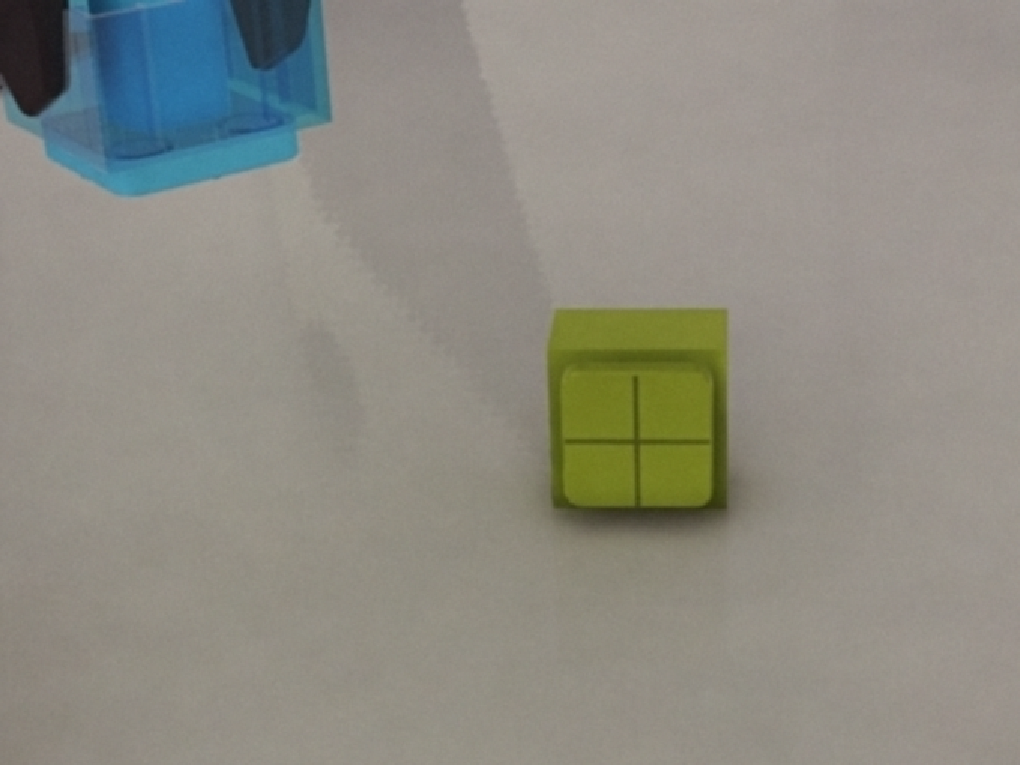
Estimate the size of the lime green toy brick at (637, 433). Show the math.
Actual size ≈ 3.7 cm
Opposite edges: (637, 308), (637, 509)
Size in the image = 509 - 308 = 201 px
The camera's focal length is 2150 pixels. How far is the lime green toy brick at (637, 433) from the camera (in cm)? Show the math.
Depth = focal length · actual size / size in the image = 2150 · 3.7 / 201 = 39.6 cm
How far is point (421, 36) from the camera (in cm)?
70.4
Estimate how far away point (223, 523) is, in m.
0.391
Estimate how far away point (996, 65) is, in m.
0.653
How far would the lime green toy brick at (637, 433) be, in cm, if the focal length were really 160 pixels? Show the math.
Depth = focal length · actual size / size in the image = 160 · 3.7 / 201 = 2.9 cm
